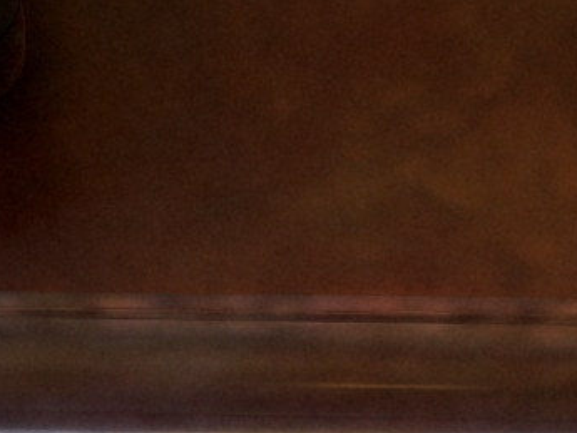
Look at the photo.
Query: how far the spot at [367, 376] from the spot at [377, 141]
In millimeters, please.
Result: 24 mm
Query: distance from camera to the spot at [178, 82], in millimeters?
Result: 123 mm
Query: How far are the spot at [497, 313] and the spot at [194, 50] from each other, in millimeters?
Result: 41 mm
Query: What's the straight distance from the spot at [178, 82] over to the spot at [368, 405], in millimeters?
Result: 38 mm
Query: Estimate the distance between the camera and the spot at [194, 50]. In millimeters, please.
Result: 125 mm
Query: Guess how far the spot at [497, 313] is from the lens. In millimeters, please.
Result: 111 mm
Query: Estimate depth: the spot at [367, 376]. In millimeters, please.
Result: 113 mm
